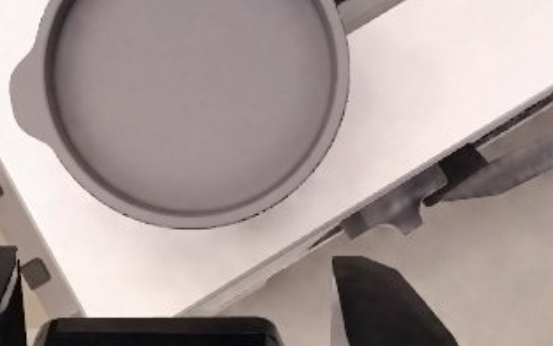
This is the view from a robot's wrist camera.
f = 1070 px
Query: How far away does point (204, 0) sit from the point where this was shot? (in millimetres) Answer in a sentence.
Result: Along the camera's viewing axis, point (204, 0) is 225 mm out.
Query: How far away does point (290, 175) sit from the point where this was shot? (in millimetres) Answer in a sentence.
Result: Along the camera's viewing axis, point (290, 175) is 219 mm out.
Query: How far away does point (460, 161) sit from the point where this was shot? (in millimetres) Answer in a sentence.
Result: Along the camera's viewing axis, point (460, 161) is 458 mm out.
Query: How far away does point (444, 78) sit from the point where this was shot? (in millimetres) Answer in a sentence.
Result: Along the camera's viewing axis, point (444, 78) is 306 mm out.
